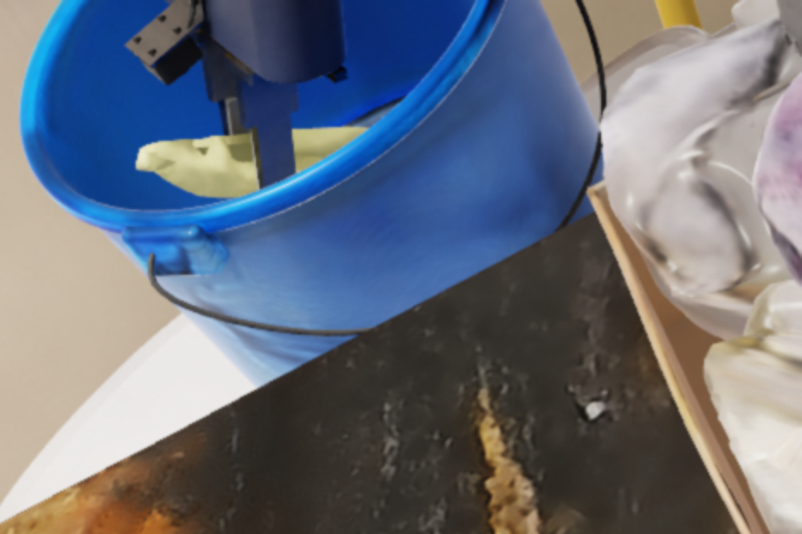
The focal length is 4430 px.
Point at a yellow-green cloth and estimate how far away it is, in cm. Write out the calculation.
Position in the image: (177, 158)
Edge pixels: (194, 139), (198, 195)
Size in the image = √((198 − 194)² + (195 − 139)²) = 56 px
Real size ≈ 2.8 cm
Depth = focal length × real size ÷ size in the image = 4430 × 2.8 ÷ 56 = 221.5 cm
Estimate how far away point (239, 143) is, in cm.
217.8
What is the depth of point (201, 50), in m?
2.167
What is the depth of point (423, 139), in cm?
206.5
